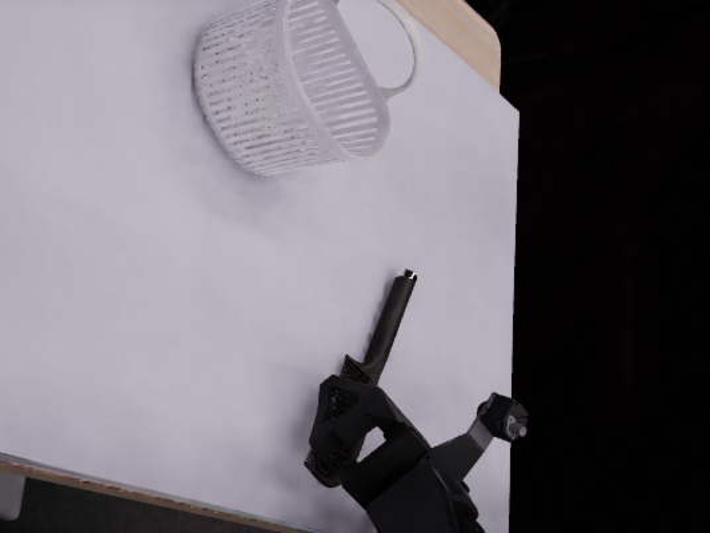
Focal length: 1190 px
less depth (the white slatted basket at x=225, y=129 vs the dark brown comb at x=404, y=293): the white slatted basket
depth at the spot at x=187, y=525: 170.3 centimeters
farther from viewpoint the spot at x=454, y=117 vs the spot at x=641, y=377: the spot at x=641, y=377
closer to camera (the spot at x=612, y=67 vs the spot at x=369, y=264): the spot at x=369, y=264
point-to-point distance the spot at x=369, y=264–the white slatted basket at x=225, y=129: 21.5 centimeters
